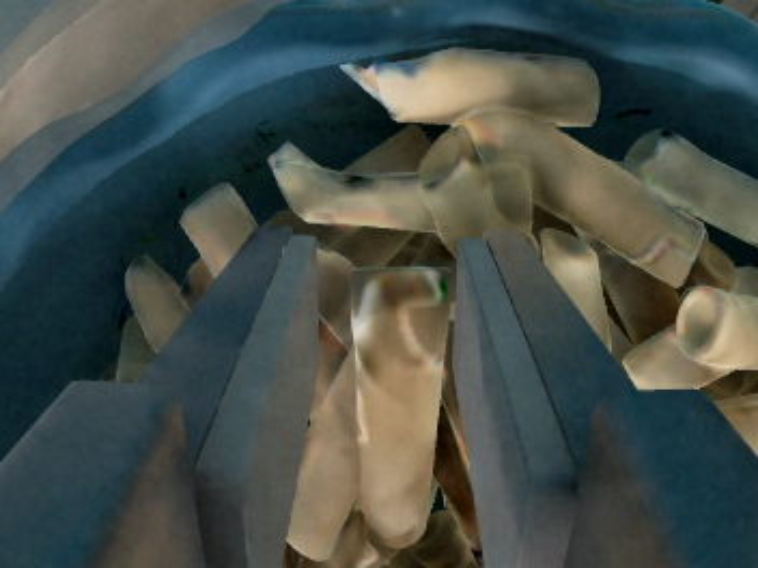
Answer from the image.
* **the rolled pastry at (x=388, y=295) est. width (centimeters):** 1.2
* **the rolled pastry at (x=388, y=295) z-depth (centimeters):** 8.7
